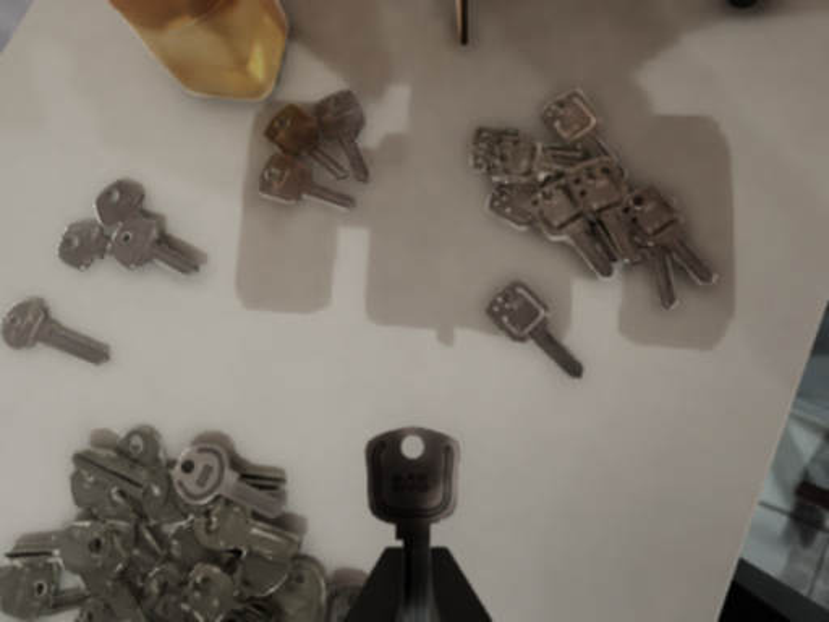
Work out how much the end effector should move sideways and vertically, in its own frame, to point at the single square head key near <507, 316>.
Right: 3.8 cm, then up: 3.3 cm.
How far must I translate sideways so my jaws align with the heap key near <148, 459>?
Left: 11.0 cm.
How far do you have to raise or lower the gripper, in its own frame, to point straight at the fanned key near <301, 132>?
Up: 10.7 cm.
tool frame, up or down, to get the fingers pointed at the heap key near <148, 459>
Down.
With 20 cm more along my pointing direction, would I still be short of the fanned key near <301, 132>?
Nope.
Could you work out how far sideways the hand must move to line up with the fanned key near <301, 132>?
Left: 5.1 cm.
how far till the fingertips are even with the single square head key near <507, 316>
9.2 cm.
